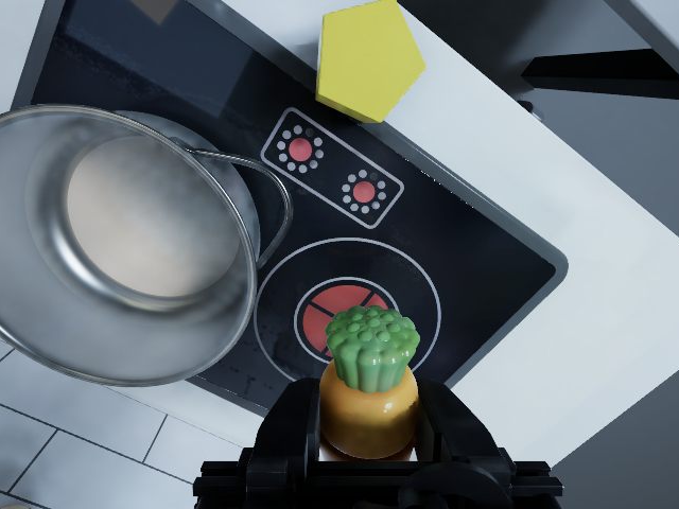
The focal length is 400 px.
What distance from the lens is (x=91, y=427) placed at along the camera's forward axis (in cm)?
22.9

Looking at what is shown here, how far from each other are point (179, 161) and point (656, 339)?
0.943 ft

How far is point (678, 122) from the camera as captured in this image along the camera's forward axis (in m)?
0.72

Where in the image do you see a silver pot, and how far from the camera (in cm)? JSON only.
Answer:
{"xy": [157, 221], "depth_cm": 20.2}

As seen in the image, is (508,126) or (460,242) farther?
(460,242)

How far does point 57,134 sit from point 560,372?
301mm

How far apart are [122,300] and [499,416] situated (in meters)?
0.24

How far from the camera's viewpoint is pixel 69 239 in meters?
0.20

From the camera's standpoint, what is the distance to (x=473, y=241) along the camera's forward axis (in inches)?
8.23

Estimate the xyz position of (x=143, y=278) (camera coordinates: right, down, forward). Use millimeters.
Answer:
(-106, 13, 216)

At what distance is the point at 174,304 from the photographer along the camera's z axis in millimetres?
221

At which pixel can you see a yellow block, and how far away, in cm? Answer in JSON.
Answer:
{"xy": [364, 73], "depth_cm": 14.0}

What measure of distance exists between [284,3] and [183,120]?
0.221 ft

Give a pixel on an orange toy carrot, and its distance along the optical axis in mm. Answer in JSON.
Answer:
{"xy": [375, 427], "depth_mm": 127}

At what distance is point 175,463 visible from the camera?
0.24 m

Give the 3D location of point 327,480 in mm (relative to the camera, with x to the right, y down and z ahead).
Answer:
(-3, 61, 108)

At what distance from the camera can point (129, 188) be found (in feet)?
0.64

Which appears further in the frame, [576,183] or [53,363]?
[576,183]

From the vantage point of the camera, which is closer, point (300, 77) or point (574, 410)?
point (300, 77)

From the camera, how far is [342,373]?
0.13 m
